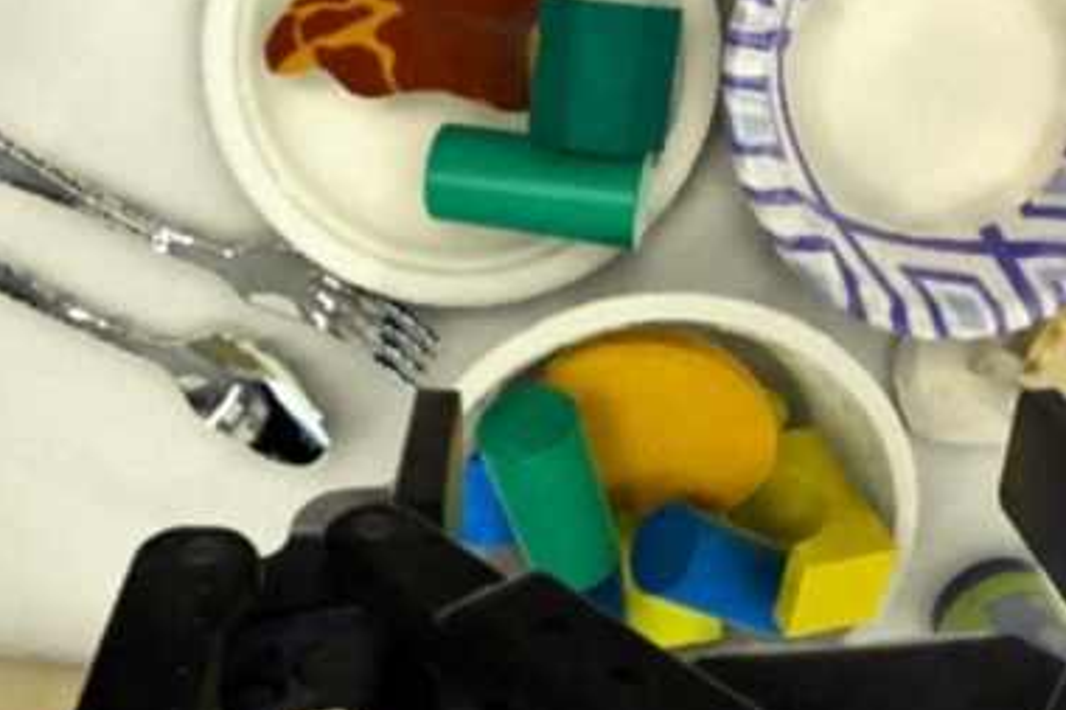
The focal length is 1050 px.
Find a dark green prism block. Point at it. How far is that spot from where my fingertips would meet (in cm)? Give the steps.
Where the fingertips would meet: pixel (737, 407), depth ≈ 17.1 cm
Dark green prism block: pixel (612, 68), depth ≈ 27.1 cm
Ahead = object depth − fingertip depth = 27.1 − 17.1 = 10.0 cm
Right of the fingertips ≈ -1.7 cm
Down from the fingertips ≈ -7.4 cm
Distance = √(ahead² + right² + down²) = √(10.0² + (-1.7)² + (-7.4)²) = 12.6 cm
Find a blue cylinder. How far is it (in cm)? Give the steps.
Position in the image: (691, 568)
Edges: (702, 614), (734, 525)
Size in the image = √((734 − 702)² + (614 − 525)²) = 95 px
Physical size ≈ 2.8 cm
Depth = focal length × physical size ÷ size in the image = 1050 × 2.8 ÷ 95 = 30.9 cm
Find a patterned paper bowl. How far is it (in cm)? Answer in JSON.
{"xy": [966, 1], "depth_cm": 30.5}
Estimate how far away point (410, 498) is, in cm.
12.1
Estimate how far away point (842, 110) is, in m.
0.315
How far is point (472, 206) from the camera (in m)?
0.292
